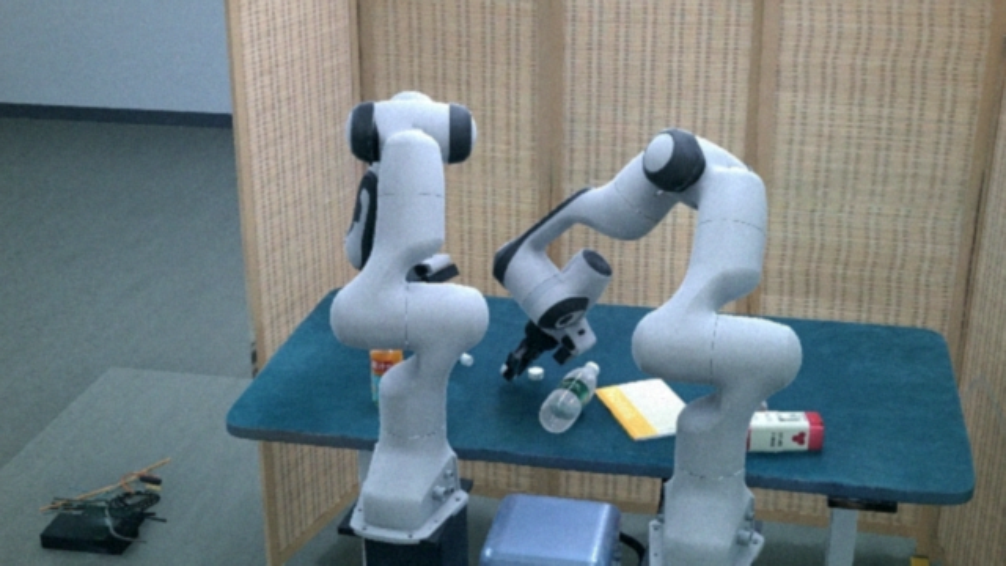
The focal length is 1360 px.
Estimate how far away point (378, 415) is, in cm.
260.9
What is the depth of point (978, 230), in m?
3.11
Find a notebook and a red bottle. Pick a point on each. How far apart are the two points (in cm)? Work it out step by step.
Notebook: at (657, 400), depth: about 264.2 cm
Red bottle: at (778, 434), depth: about 244.8 cm
Offset in the image plane: about 20.2 cm
Depth offset = 264.2 - 244.8 = 19.4 cm
Distance = sqrt(offset in the image plane^2 + depth offset^2) = sqrt(20.2^2 + 19.4^2) = 28.0 cm
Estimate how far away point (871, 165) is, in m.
3.13
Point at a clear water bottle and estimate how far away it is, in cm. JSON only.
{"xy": [555, 414], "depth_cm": 251.7}
